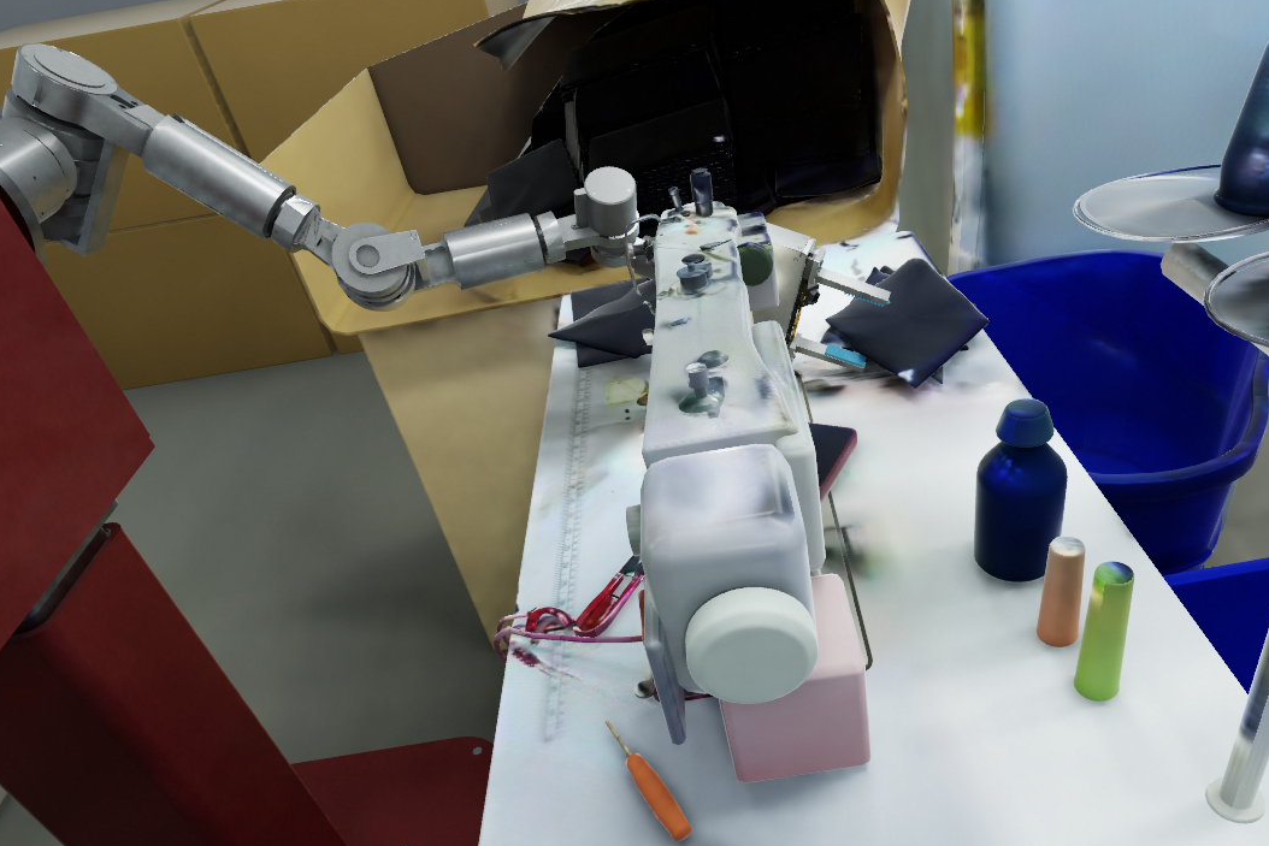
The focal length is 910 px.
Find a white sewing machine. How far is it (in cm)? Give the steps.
Position in the image: (716, 443)
Endpoints: (640, 505), (816, 465)
Size in the image = sqrt((816 - 640)**2 + (505 - 465)**2) = 180 px
True size ~ 11.3 cm
Distance from the camera = focal length * true size / size in the image = 910 * 11.3 / 180 = 57.1 cm
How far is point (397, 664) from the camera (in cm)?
183.1
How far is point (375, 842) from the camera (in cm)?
112.5
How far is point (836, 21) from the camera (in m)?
1.402
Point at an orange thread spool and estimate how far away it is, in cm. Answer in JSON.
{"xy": [1062, 608], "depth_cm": 65.9}
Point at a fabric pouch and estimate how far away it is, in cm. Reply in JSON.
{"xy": [919, 344], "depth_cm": 102.8}
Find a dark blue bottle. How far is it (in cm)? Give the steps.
Position in the image: (1019, 504)
Endpoints: (1012, 582), (1029, 398)
Size in the image = sqrt((1029 - 1012)**2 + (582 - 398)**2) = 185 px
True size ~ 15.0 cm
Distance from the camera = focal length * true size / size in the image = 910 * 15.0 / 185 = 73.8 cm
